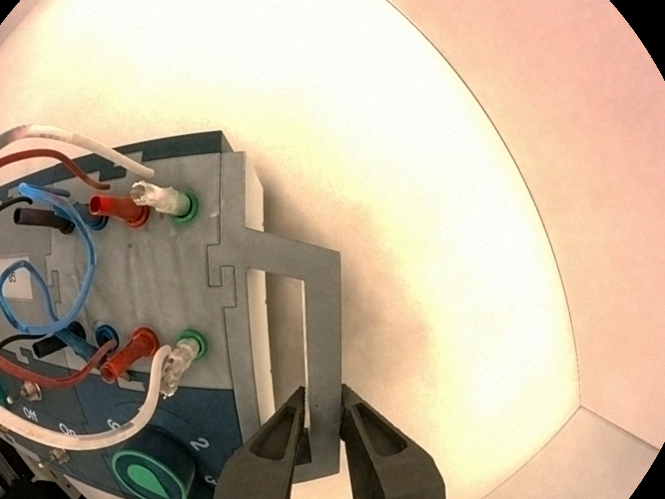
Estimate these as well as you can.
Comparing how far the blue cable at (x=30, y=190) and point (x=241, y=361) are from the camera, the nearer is the blue cable at (x=30, y=190).
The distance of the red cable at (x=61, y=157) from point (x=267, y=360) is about 15.3 cm.
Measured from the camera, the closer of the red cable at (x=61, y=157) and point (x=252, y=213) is the red cable at (x=61, y=157).
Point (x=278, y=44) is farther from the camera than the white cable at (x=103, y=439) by 15.2 cm.
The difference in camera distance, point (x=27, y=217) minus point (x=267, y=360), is -10.1 cm.
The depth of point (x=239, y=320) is 10.0 cm.
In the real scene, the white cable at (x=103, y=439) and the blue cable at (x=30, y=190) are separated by 7.4 cm, point to point.
